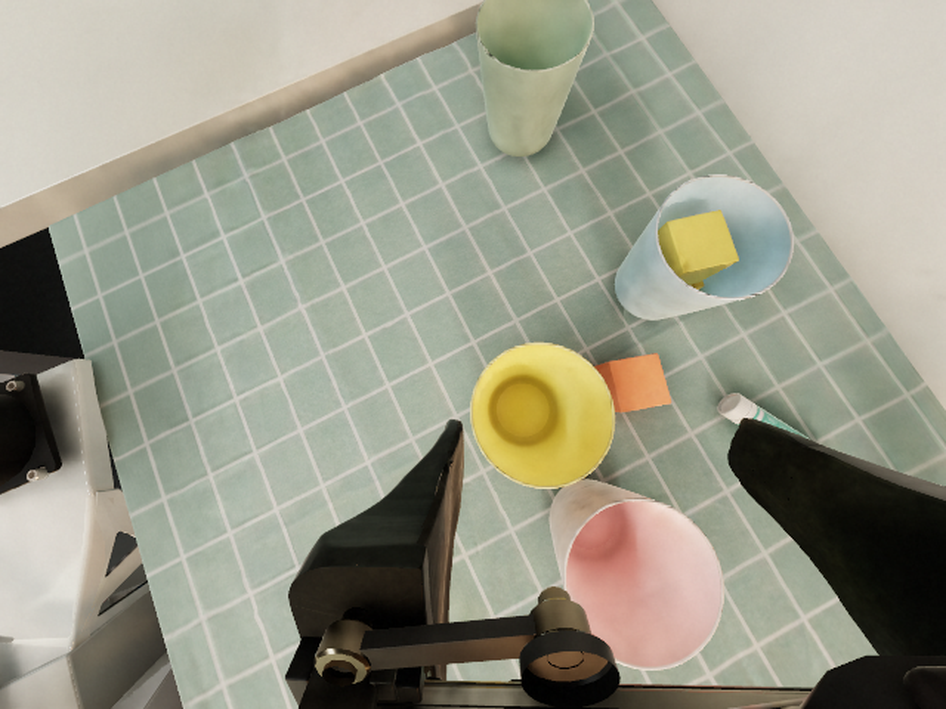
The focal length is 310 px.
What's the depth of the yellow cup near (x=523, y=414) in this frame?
24.0 cm

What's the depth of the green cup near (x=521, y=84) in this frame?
20.4 cm

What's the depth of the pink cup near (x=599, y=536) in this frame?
22.5 cm

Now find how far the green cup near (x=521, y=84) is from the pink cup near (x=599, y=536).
31.8 cm

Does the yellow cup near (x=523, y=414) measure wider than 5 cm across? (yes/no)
Yes

